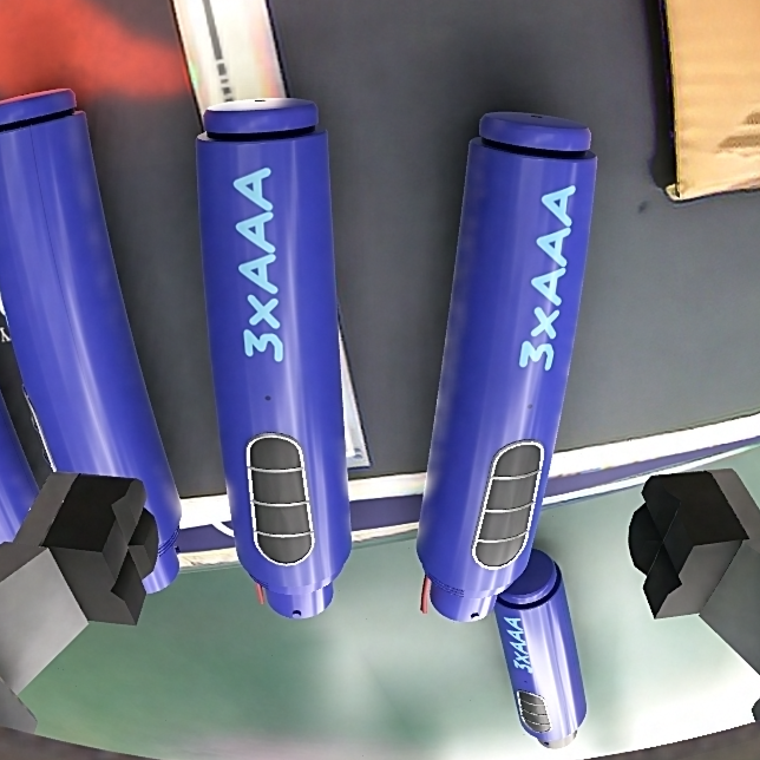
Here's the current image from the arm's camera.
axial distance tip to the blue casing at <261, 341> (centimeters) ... 6.0
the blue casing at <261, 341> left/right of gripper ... left
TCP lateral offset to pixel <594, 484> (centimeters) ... right: 8.1
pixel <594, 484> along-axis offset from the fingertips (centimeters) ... 9.4
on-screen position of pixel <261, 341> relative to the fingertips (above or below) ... above
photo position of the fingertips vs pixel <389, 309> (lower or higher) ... lower
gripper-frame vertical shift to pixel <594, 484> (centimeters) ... down: 8.8
